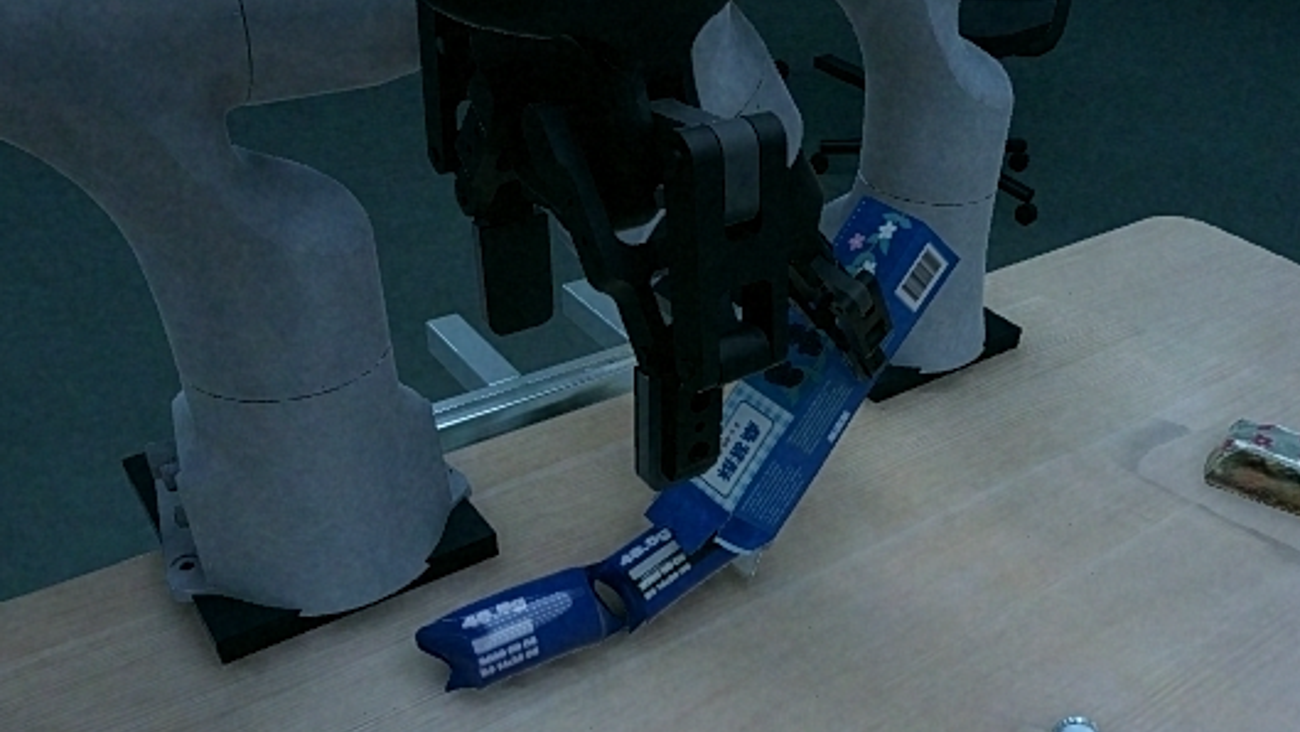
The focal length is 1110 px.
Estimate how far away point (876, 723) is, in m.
0.634
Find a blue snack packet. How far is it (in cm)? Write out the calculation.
Location: (652, 558)
Opposite edges: (644, 533), (686, 594)
Size in the image = √((686 - 644)² + (594 - 533)²) = 74 px
Physical size ≈ 4.5 cm
Depth = focal length × physical size / size in the image = 1110 × 4.5 / 74 = 67.5 cm
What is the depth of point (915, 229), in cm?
64.9
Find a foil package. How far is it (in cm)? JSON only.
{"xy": [1296, 470], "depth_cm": 80.4}
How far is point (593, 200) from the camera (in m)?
0.258
